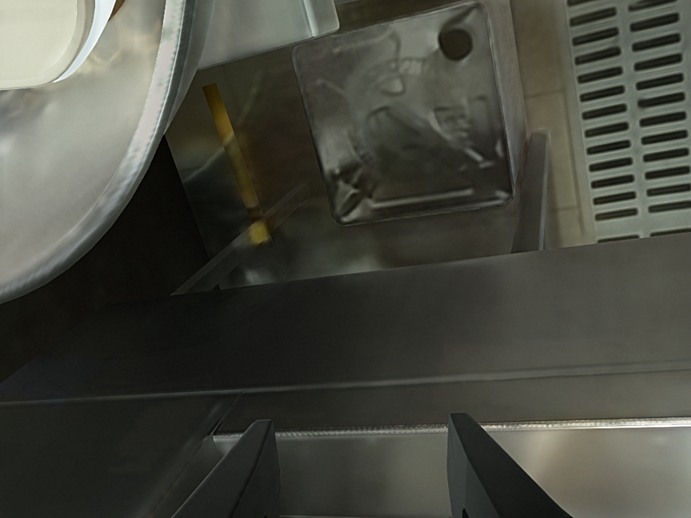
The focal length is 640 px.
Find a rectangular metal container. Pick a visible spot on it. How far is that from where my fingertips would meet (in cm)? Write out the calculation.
Where the fingertips would meet: pixel (362, 445), depth ≈ 10.8 cm
Rectangular metal container: pixel (422, 150), depth ≈ 78.9 cm
Ahead = object depth - fingertip depth = 78.9 - 10.8 = 68.1 cm
Right of the fingertips ≈ 9.1 cm
Down from the fingertips ≈ -16.5 cm
Distance = √(ahead² + right² + down²) = √(68.1² + 9.1² + (-16.5)²) = 70.7 cm
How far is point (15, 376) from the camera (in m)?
0.647
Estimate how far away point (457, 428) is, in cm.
9.7
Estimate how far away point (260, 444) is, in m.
0.094
